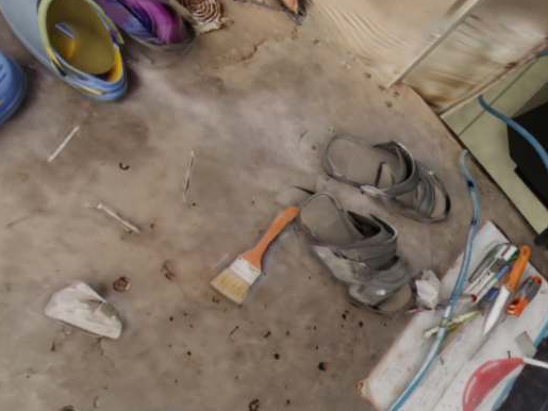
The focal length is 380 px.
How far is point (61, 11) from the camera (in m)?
0.578
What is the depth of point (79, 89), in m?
0.590
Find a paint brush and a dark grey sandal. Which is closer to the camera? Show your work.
Paint brush: at (226, 284), depth ≈ 57.2 cm
Dark grey sandal: at (388, 166), depth ≈ 66.9 cm
Depths: 57.2 < 66.9
Closer: paint brush
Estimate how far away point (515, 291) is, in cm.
69.0
